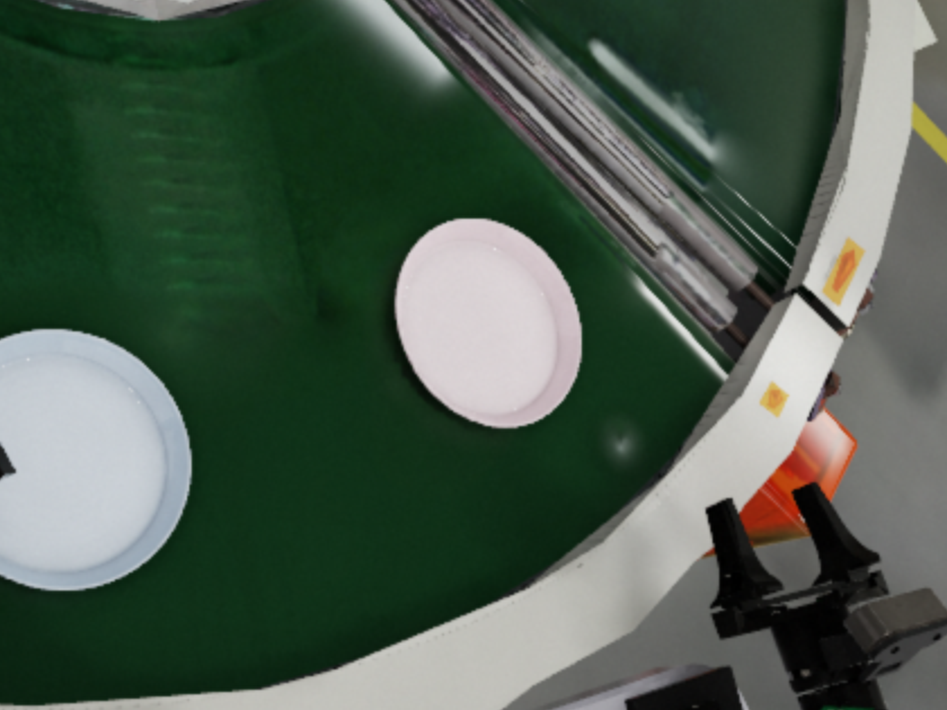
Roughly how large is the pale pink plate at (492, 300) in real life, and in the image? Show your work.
Actual span ≈ 17.9 cm
Opposite edges: (412, 246), (563, 397)
Apparent span = √((563 - 412)² + (397 - 246)²) = 214 px
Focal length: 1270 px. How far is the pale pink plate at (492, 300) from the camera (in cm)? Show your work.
Distance from the camera = focal length · actual span / apparent span = 1270 · 17.9 / 214 = 106.2 cm
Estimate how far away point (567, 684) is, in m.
1.989
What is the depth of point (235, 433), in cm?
94.1
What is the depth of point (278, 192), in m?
1.005
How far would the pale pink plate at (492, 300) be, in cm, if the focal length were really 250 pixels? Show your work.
Distance from the camera = focal length · actual span / apparent span = 250 · 17.9 / 214 = 20.9 cm
